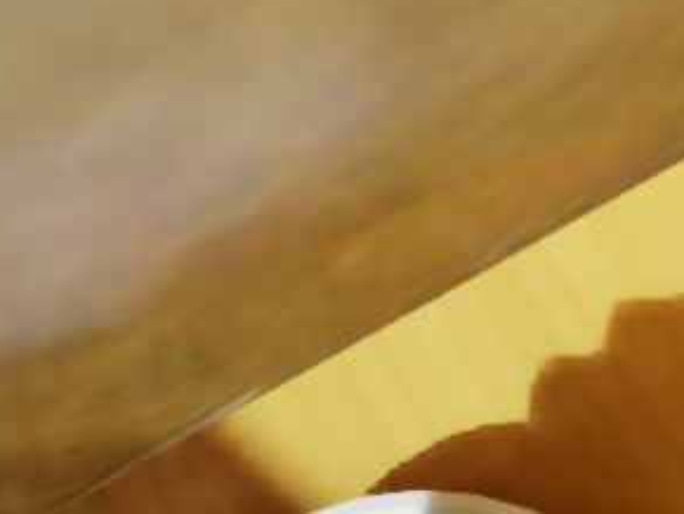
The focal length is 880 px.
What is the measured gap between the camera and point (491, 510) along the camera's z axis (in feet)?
0.280

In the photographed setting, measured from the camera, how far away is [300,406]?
5.30 inches

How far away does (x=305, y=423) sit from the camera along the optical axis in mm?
134

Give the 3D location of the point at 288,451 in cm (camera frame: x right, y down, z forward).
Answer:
(-0.8, 3.0, 13.2)

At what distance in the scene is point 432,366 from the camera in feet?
0.448

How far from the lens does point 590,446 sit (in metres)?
0.132

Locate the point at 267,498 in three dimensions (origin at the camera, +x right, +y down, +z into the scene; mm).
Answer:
(-11, 37, 130)

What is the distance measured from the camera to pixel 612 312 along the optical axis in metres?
0.139

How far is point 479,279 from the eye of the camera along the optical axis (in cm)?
14.2

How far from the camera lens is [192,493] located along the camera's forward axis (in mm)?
130

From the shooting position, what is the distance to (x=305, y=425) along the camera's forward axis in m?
0.134

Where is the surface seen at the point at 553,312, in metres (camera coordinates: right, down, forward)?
(0.033, 0.009, 0.140)
